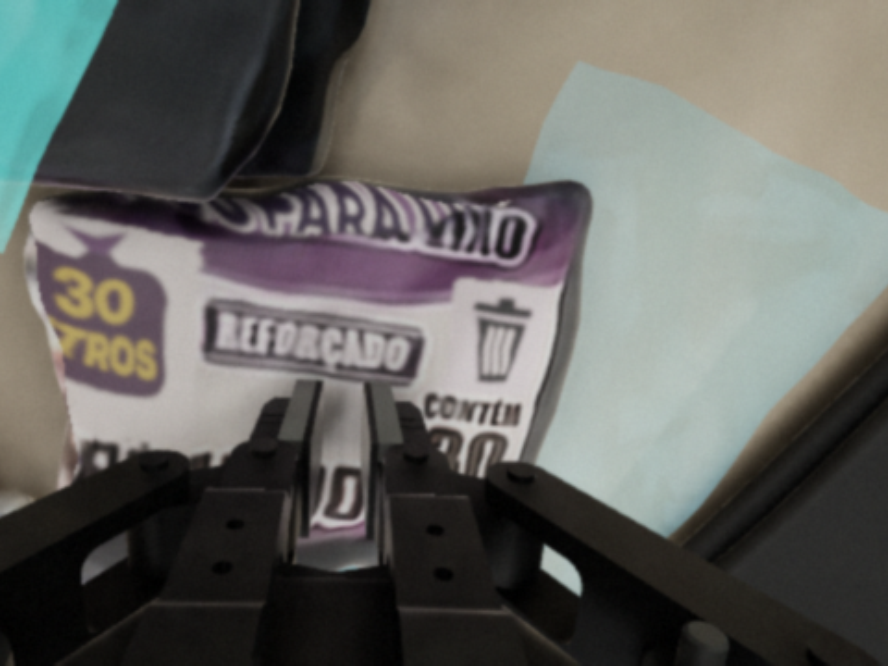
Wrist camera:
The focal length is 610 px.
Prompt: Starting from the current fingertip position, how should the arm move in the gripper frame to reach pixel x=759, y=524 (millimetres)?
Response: right by 137 millimetres, down by 53 millimetres and forward by 36 millimetres

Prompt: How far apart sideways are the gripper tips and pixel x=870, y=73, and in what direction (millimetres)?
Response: right by 158 millimetres

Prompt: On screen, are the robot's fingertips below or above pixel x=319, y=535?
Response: above

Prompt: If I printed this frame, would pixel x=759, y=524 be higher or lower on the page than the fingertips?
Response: lower

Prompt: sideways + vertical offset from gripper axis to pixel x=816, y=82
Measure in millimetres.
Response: right by 142 millimetres and up by 86 millimetres

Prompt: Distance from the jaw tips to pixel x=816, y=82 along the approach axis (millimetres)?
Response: 57 millimetres

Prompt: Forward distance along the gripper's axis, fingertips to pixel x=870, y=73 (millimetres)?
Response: 57 millimetres

